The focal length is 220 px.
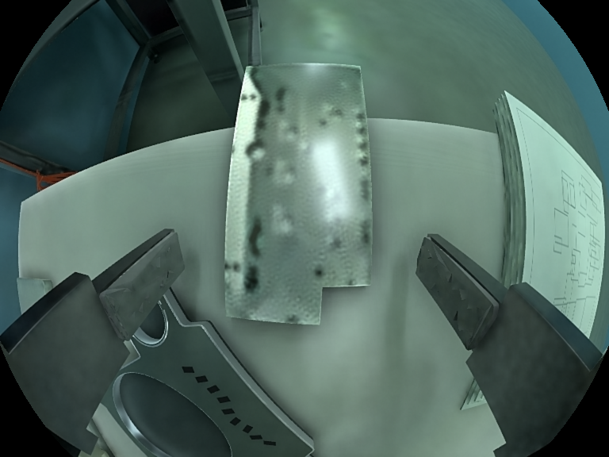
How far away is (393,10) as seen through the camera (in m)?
0.953

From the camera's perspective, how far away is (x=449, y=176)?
96 millimetres

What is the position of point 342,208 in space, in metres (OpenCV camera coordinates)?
(0.015, -0.008, 0.086)

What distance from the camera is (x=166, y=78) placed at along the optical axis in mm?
886

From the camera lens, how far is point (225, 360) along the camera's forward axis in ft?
0.257

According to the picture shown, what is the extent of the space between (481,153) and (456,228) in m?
0.053

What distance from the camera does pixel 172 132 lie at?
845 millimetres

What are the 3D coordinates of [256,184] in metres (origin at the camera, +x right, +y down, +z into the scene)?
(-0.019, -0.018, 0.088)

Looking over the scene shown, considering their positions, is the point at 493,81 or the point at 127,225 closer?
the point at 127,225

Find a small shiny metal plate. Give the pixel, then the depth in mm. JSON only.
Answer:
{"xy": [312, 209], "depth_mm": 86}

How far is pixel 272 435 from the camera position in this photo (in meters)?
0.074

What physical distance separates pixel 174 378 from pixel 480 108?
1511 millimetres

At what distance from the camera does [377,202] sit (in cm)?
9.4

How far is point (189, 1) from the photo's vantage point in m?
0.147

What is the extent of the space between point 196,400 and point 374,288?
3.92 inches

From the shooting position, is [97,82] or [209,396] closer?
[209,396]

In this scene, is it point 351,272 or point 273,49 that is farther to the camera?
point 273,49

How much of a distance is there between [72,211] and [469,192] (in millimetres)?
247
